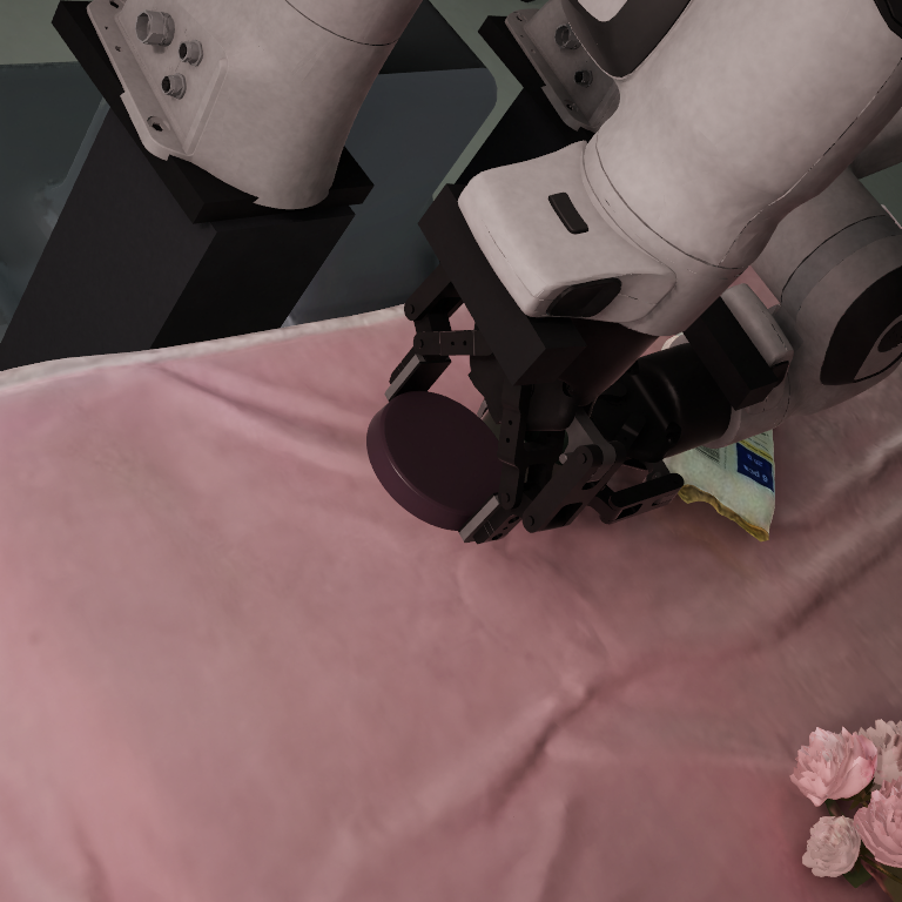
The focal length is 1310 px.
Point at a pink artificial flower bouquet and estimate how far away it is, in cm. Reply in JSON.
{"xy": [834, 855], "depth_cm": 82.2}
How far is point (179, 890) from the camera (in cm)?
61.2
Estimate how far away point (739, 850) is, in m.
0.821
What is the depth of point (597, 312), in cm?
54.6
